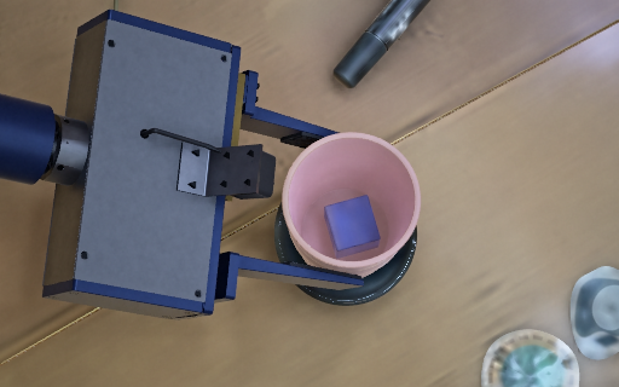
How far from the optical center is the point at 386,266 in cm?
94.2

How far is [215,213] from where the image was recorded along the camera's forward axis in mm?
807

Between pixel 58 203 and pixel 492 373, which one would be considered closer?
pixel 58 203

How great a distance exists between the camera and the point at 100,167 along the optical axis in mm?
774

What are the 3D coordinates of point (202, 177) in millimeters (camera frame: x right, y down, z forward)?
(-58, -9, 804)

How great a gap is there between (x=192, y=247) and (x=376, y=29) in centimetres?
25.3

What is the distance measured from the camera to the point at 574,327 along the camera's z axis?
3.124 ft

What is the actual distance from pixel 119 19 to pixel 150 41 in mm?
21

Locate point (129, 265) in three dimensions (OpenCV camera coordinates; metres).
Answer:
(-0.095, 0.038, 0.775)

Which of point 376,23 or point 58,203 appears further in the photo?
point 376,23

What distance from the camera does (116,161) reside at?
779 mm

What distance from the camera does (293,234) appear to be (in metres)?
0.834

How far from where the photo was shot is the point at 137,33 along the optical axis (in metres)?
0.797

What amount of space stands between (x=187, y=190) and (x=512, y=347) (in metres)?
0.268

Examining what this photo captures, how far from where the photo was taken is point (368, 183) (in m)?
0.919

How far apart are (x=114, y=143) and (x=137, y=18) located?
71mm

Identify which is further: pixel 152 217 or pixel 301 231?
pixel 301 231
